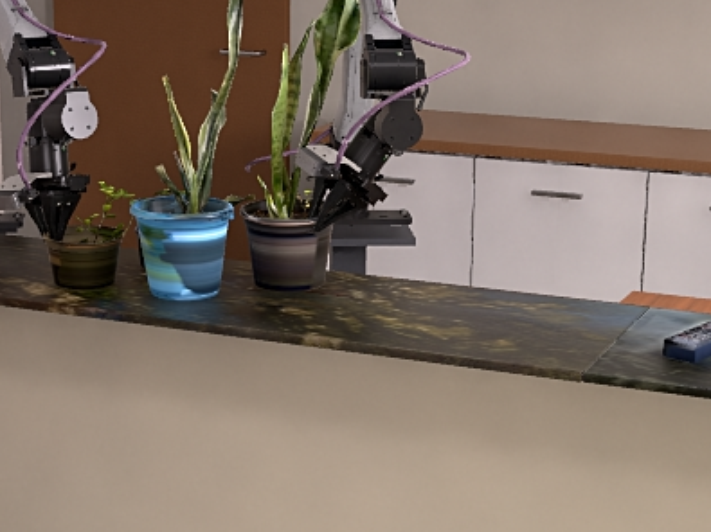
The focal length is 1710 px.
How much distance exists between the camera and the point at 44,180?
2.429 m

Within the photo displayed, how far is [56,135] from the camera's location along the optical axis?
2403 mm

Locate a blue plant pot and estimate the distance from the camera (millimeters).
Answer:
[193,247], 2343 millimeters

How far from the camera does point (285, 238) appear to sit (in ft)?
7.862

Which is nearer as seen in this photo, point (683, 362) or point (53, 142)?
point (683, 362)

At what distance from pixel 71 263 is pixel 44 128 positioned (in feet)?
0.647

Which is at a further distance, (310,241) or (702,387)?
(310,241)

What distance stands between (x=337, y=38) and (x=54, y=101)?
404 mm

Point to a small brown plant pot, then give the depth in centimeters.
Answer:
[80, 243], 239.3 centimeters

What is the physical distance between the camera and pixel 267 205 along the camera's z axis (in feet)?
8.010

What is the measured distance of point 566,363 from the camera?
209.9cm

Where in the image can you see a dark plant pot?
[292, 234]

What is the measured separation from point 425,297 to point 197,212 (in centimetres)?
34.2

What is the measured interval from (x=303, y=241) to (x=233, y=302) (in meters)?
0.134

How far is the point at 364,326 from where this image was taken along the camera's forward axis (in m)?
2.255

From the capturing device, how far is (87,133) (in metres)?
2.389

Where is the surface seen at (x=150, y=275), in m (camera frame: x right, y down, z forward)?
(-0.286, 0.014, 2.382)

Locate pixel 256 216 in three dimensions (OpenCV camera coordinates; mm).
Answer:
(-141, -71, 2447)

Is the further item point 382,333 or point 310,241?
point 310,241

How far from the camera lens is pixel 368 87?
2372 mm
